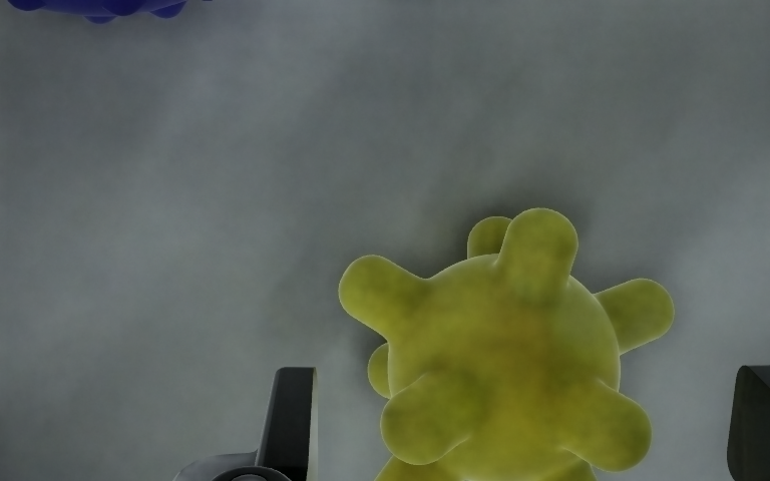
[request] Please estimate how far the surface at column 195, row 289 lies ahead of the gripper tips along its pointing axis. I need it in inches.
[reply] Approx. 2.1 inches.
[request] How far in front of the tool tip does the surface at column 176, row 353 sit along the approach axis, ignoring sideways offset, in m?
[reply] 0.052 metres more.
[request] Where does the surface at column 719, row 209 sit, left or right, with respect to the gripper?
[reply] My answer: right.
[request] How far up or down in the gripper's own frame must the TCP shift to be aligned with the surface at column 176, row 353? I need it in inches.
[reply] Go 0.5 inches down.
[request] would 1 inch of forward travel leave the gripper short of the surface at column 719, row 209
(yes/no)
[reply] Yes
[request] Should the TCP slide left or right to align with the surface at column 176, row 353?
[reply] Left, judging by the image.
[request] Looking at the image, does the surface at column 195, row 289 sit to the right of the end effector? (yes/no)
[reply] No
